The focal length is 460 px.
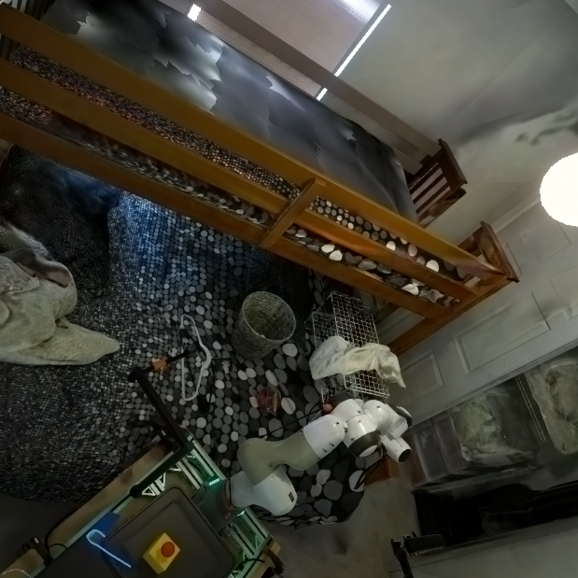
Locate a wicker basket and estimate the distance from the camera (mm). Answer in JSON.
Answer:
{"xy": [253, 338], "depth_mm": 2108}

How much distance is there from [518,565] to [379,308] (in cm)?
146.3

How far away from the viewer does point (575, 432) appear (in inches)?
109.69

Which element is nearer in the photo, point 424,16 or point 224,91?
point 224,91

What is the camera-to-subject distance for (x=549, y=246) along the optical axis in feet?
9.153

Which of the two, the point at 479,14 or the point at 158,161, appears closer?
the point at 158,161

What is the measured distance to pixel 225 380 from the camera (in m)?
2.112

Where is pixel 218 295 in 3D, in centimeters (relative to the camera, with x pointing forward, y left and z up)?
(241.4, 37.3, -3.3)

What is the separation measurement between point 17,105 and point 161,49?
63.9 centimetres

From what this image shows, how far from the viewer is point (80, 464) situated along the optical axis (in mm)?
1779

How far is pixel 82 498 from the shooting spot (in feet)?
6.565

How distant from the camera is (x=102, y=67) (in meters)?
1.226

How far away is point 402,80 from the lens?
7.953ft

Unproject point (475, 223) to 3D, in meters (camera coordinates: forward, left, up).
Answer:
(3.293, -1.329, 0.468)

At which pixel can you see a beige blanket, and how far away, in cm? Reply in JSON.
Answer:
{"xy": [20, 285], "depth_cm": 158.6}

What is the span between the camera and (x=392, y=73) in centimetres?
238.8

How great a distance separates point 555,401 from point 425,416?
79.0cm

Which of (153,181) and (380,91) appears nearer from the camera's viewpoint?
(153,181)

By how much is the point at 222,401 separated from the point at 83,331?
663 mm

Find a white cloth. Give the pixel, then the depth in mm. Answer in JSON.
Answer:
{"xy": [387, 365], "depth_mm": 2165}
